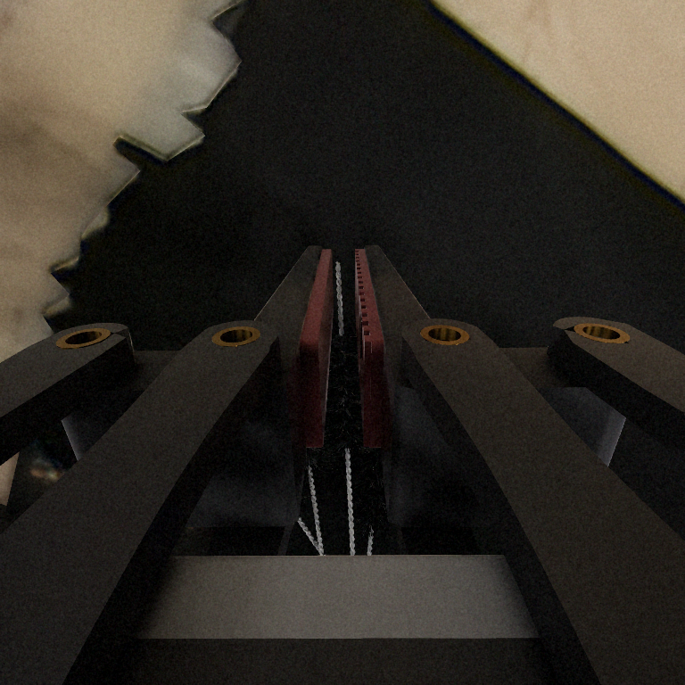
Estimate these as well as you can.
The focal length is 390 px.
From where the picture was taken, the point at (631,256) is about 15.6 centimetres away.
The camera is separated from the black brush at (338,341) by 13.3 centimetres.
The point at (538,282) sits 15.3 centimetres from the camera.
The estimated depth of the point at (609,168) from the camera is 14.8 centimetres.
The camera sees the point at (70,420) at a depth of 4.9 centimetres.
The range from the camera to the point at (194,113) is 12.5 centimetres.
